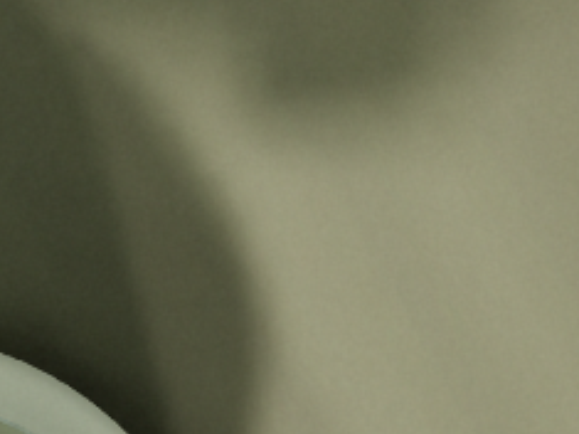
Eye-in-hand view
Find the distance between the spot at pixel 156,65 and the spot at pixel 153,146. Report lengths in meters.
Straight line: 0.013 meters.
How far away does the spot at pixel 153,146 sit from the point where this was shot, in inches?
The spot at pixel 153,146 sits about 6.3 inches away.
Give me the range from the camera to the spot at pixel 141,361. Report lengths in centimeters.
I'd say 15.8 centimeters.
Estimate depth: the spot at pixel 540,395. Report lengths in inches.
About 6.7 inches.
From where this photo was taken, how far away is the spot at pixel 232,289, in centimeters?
It's about 16.1 centimeters away.
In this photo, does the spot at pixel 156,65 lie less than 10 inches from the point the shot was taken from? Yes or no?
Yes
